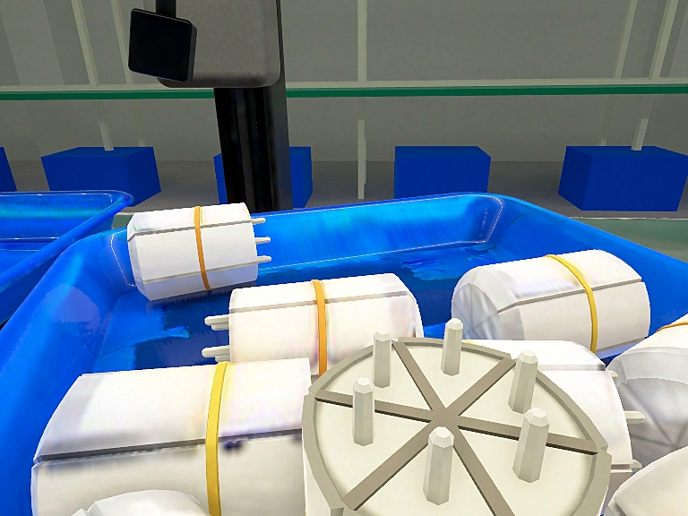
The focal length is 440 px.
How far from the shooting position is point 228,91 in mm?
736

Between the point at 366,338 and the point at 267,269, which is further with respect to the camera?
the point at 267,269

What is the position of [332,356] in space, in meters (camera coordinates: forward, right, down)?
(0.121, -0.003, 0.027)

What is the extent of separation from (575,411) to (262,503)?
60 mm

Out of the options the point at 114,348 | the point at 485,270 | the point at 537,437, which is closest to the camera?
the point at 537,437

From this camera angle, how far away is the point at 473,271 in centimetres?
15.0

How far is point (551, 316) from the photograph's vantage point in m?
0.134

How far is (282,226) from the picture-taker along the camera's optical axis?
249 millimetres

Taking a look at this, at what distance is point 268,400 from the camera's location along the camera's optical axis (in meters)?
0.091

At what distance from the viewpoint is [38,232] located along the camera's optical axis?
296 millimetres

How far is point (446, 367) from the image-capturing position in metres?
0.068

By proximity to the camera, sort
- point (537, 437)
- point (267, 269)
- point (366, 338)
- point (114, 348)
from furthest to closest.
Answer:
1. point (267, 269)
2. point (114, 348)
3. point (366, 338)
4. point (537, 437)

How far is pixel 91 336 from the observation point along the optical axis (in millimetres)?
177

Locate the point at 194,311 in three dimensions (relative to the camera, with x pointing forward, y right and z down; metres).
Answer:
(0.201, -0.069, 0.024)

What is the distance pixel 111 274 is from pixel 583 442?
22.0cm

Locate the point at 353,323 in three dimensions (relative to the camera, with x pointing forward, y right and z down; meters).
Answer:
(0.124, 0.003, 0.019)

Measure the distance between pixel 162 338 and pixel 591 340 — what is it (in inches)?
6.29

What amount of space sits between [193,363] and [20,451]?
0.057 meters

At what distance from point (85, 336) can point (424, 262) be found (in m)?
0.170

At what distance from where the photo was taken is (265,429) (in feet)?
0.285

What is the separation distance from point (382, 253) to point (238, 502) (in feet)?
0.628

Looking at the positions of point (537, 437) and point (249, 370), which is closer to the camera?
point (537, 437)

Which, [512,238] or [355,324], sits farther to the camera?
[512,238]
